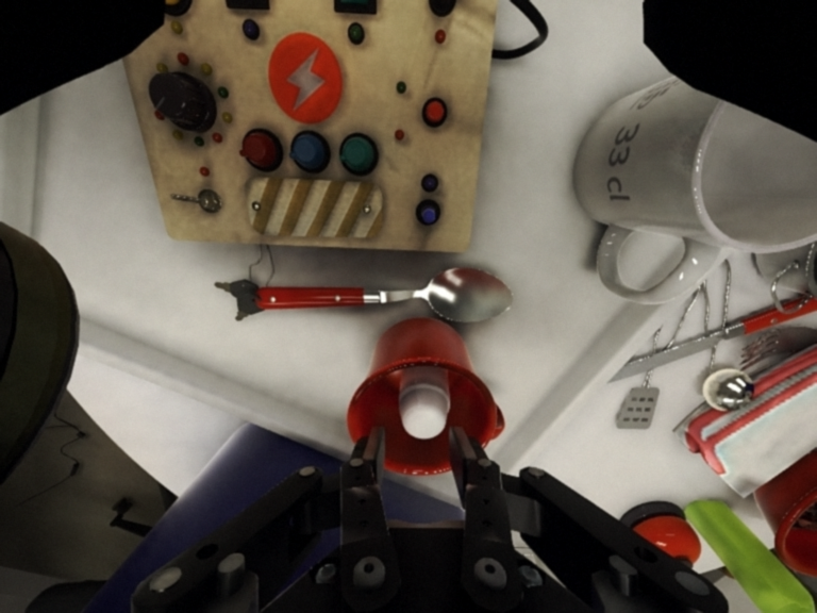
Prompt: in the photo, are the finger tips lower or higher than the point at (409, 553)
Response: higher

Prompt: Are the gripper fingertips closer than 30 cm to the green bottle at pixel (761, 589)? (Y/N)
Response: N

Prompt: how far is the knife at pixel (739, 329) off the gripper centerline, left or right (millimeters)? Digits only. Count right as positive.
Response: 261

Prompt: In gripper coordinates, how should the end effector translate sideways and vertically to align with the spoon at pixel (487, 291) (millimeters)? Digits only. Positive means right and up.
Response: 53, 88

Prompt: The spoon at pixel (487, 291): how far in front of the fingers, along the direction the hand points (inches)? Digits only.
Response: 2.0

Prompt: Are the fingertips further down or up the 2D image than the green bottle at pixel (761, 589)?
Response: up

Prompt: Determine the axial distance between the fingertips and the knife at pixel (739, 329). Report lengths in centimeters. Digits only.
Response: 7.3

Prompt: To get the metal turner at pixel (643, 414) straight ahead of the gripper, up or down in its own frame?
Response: down

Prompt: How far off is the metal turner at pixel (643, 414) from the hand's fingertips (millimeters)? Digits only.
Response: 241

